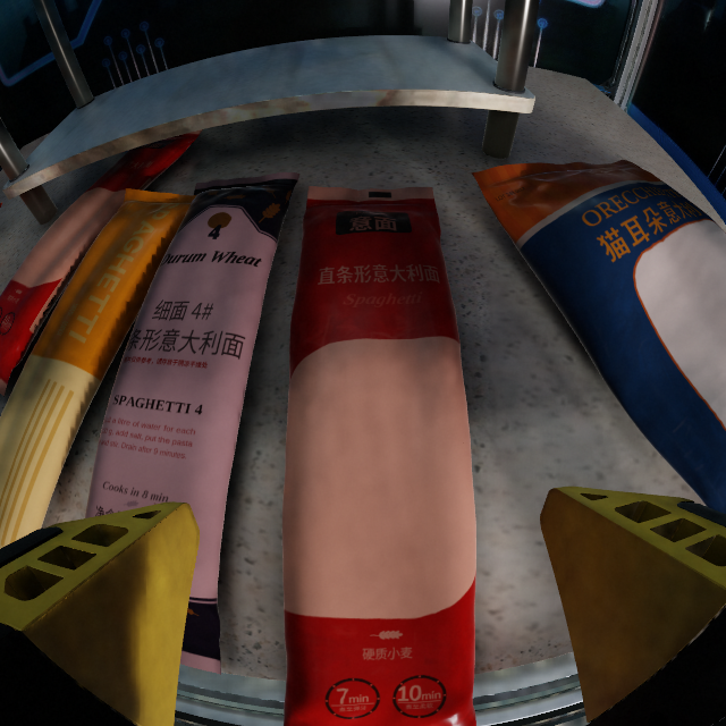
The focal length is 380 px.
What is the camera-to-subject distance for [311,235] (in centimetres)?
20.0

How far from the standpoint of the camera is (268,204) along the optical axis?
22.0 cm

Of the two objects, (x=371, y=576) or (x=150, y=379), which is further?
(x=150, y=379)

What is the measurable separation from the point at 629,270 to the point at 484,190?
9.7 cm

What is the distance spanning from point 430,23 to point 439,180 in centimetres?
40.4

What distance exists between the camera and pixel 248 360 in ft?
0.571

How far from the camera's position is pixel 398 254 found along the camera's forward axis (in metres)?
0.187

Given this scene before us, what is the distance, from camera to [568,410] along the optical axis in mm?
173

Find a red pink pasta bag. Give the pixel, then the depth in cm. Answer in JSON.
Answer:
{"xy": [398, 379], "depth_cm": 15.6}

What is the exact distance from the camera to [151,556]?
65mm

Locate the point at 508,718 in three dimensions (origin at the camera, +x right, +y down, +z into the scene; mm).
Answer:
(72, 176, 117)

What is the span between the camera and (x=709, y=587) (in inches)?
1.27

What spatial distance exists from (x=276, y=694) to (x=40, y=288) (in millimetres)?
301

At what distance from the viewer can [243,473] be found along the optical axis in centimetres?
16.4

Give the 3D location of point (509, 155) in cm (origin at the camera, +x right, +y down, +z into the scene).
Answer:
(13.2, -18.6, 28.6)

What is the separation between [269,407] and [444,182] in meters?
0.211

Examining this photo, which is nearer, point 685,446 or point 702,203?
point 685,446

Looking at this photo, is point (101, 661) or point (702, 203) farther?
point (702, 203)
